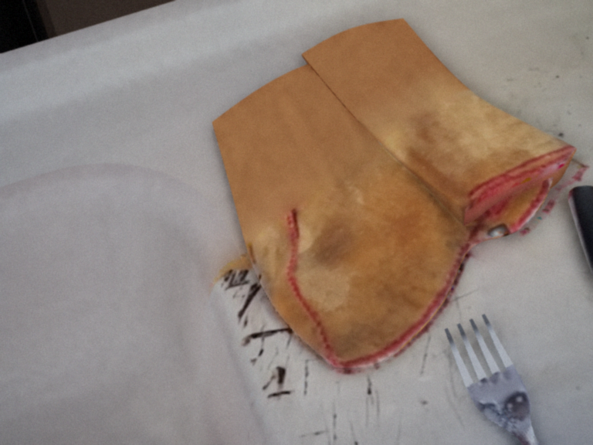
[request] how far away is the spot at pixel (402,121) from the fork at (497,392)
Give it in mm.
[reply] Approx. 139 mm.
[request] What is the Euclidean distance between the spot at pixel (108,325) and the spot at pixel (176,343), in mm?
[reply] Approx. 39 mm.
[request] Let me know the depth of the fork at (497,392). Give it in mm.
[reply] Approx. 464 mm.
[request] How far into the scene is the spot at pixel (402,121), counting from the camera, in mm?
[reply] Approx. 541 mm.
[request] Order the spot at pixel (176,343) and the spot at pixel (279,427) by distance to the camera: which is closest?
[reply] The spot at pixel (279,427).
[request] What's the as-the-crow-flies distance from the spot at pixel (204,202) to the spot at pixel (279,427), in mm?
[reply] Approx. 123 mm.
